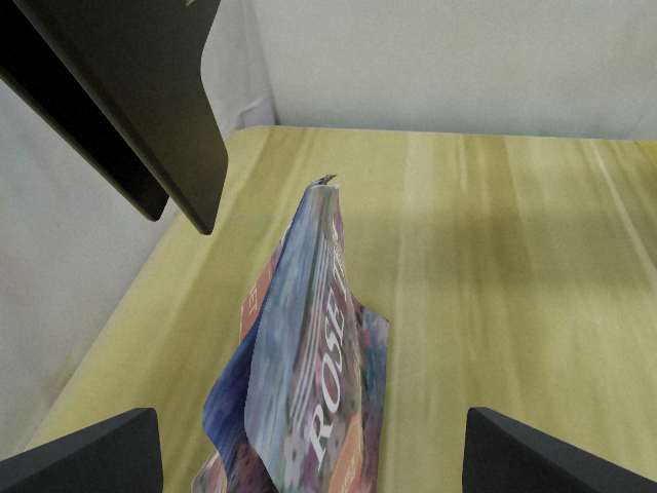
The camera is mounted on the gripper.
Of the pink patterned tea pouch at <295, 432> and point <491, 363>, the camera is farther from point <491, 363>.
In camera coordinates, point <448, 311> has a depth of 32cm.
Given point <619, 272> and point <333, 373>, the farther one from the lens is point <619, 272>.
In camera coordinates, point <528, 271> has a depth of 35cm.
